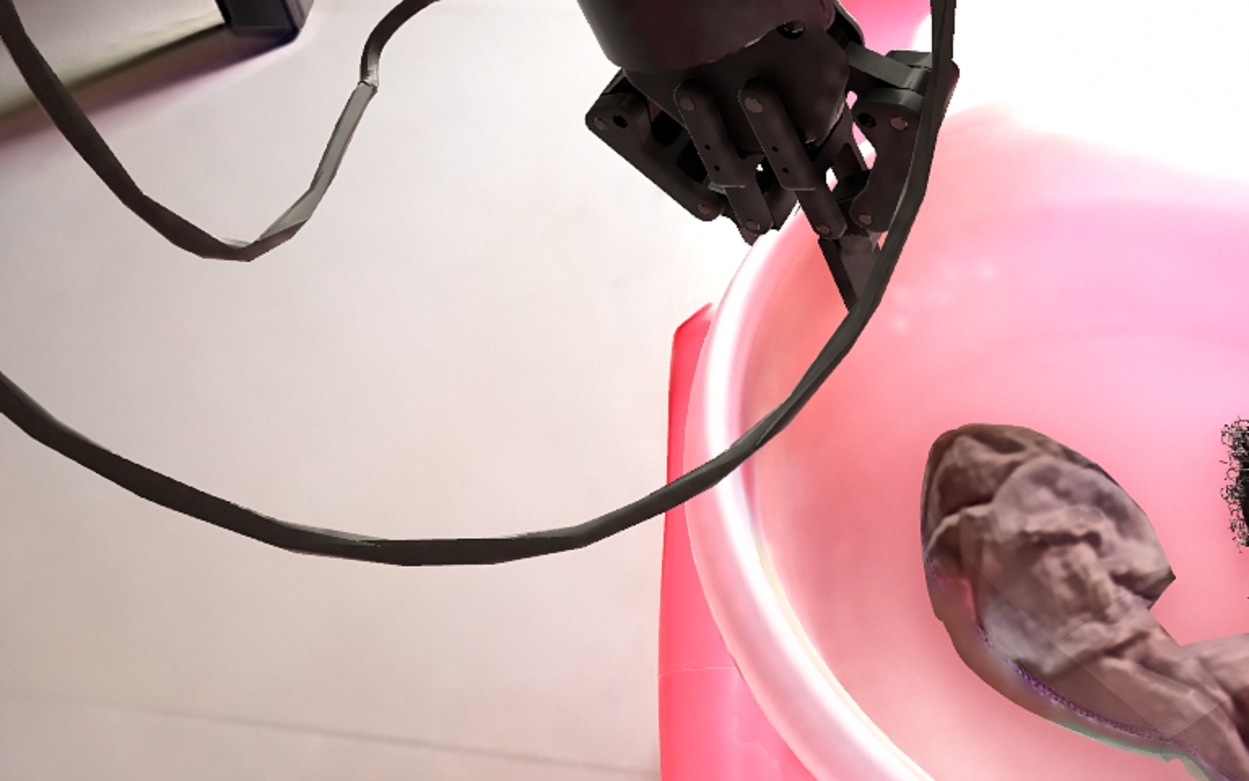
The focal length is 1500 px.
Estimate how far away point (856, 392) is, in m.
0.57
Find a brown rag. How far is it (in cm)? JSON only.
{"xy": [1009, 500], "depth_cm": 53.7}
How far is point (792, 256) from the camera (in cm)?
50.9
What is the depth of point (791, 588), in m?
0.50
